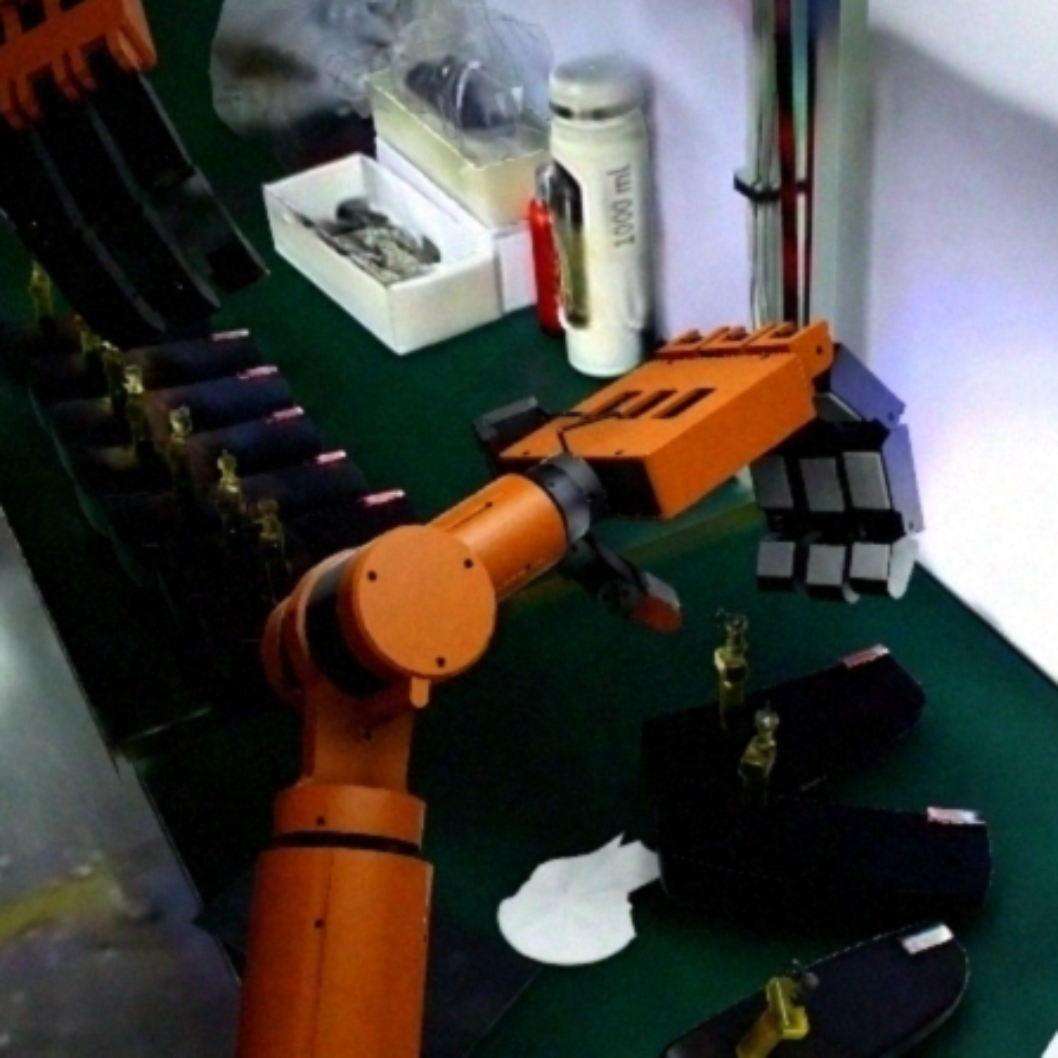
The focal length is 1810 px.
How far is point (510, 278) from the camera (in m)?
1.616
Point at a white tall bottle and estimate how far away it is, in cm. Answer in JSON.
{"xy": [597, 297], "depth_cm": 149.0}
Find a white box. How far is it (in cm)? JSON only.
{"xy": [465, 294], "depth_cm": 160.1}
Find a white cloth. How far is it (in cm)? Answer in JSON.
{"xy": [588, 893], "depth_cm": 106.2}
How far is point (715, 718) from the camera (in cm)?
109.7
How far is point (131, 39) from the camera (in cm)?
108.1
